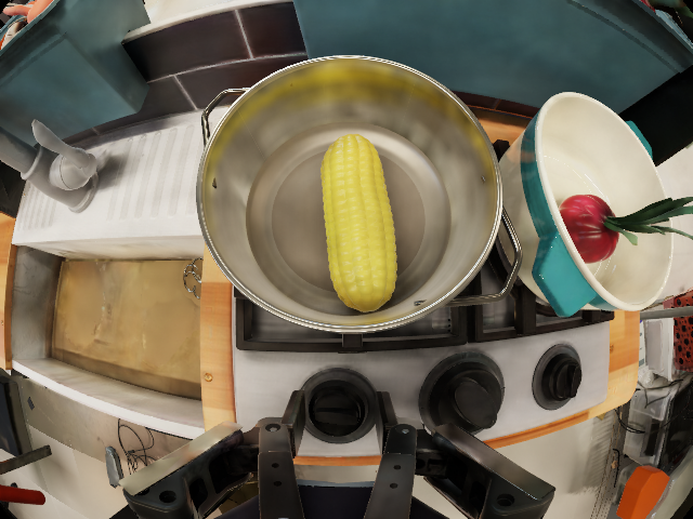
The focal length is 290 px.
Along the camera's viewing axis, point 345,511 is 6 cm out.
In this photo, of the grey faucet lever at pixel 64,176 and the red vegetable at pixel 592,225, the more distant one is the grey faucet lever.
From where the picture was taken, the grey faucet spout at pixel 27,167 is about 12 cm away.
